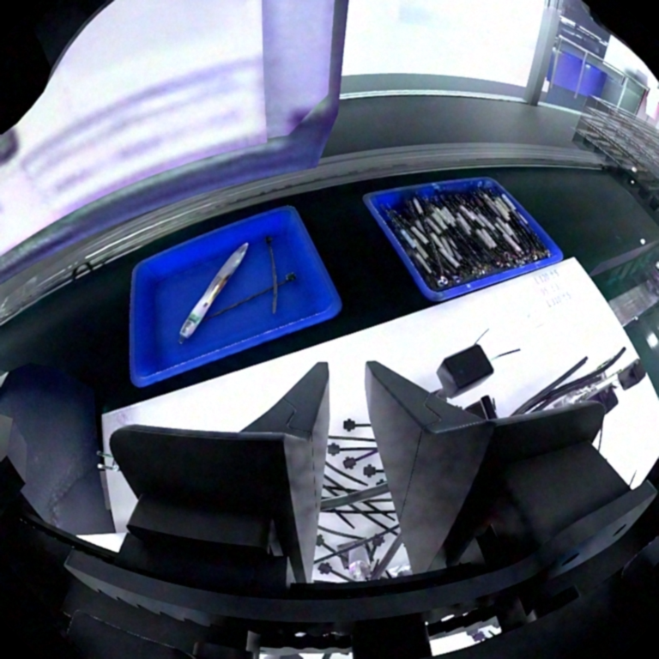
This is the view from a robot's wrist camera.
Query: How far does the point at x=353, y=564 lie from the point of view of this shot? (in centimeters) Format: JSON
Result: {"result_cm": 13.8}
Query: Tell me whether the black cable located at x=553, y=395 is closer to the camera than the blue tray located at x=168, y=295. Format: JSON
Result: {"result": true}
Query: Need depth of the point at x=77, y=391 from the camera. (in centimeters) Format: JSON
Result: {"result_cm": 24.3}
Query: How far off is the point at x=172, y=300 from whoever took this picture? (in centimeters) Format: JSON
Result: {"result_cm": 33.1}
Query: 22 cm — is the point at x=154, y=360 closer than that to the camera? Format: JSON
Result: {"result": false}
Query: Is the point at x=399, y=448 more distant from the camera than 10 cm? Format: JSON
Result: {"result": false}
